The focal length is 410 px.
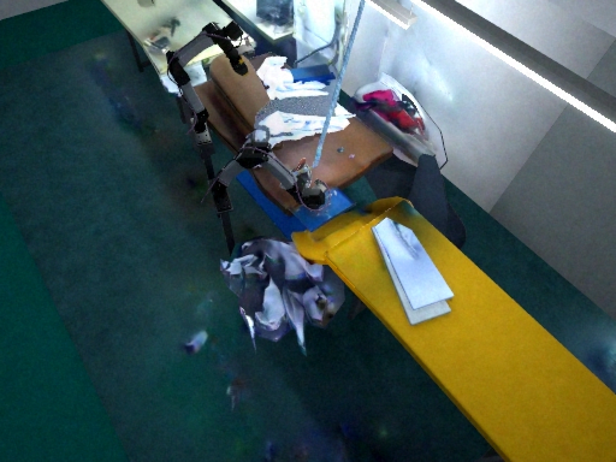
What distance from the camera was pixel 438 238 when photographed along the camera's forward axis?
1884 millimetres

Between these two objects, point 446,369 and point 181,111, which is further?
point 181,111

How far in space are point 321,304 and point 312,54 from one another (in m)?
1.641

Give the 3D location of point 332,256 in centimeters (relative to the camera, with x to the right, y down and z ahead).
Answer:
(10.9, 11.4, 180.5)

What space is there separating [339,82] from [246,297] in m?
1.114

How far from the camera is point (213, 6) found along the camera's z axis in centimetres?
301.6

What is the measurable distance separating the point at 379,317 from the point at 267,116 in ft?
3.946

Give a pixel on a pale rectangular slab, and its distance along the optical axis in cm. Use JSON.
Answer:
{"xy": [422, 314], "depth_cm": 165.9}

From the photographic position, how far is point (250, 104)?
223.3 centimetres

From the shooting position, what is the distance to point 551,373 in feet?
5.169

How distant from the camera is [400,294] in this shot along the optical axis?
1703mm

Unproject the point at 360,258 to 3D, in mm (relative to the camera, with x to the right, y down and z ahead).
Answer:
(232, 120, 1809)

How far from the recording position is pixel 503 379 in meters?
1.554

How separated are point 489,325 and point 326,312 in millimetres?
757

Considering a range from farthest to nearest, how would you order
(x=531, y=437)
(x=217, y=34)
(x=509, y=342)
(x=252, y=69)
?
1. (x=252, y=69)
2. (x=217, y=34)
3. (x=509, y=342)
4. (x=531, y=437)

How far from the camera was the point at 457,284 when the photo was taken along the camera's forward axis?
1.762 m

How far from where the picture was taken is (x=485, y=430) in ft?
4.779
